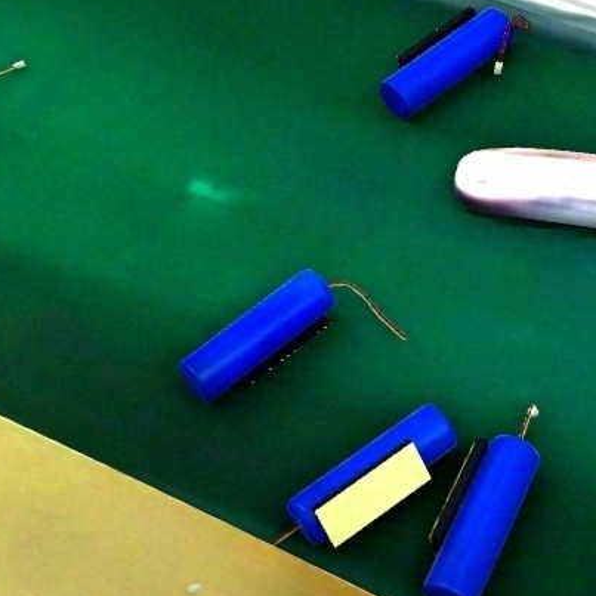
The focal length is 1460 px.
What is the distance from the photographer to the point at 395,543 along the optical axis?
0.535m

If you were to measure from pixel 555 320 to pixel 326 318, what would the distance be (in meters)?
0.093

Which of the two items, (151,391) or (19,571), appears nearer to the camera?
(19,571)

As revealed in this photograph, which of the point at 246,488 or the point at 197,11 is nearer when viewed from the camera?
the point at 246,488

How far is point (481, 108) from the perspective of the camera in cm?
66.1

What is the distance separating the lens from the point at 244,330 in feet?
1.890

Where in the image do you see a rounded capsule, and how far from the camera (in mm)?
(481,187), 612 mm

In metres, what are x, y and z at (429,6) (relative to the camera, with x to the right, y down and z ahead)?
(0.063, -0.140, 0.707)

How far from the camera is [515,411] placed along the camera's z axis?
1.841 feet

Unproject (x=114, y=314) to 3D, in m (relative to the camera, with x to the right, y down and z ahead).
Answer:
(-0.078, 0.007, 0.622)

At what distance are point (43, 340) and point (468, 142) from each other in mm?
205

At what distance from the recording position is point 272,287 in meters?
0.617

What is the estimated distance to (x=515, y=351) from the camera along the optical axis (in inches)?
22.77

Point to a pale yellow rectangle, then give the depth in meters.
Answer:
(367, 490), 0.527 meters

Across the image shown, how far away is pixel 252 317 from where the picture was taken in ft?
1.901

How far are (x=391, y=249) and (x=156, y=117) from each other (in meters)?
0.142

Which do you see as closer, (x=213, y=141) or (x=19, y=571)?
(x=19, y=571)

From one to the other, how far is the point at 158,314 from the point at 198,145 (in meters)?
0.096

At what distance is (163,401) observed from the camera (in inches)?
23.25
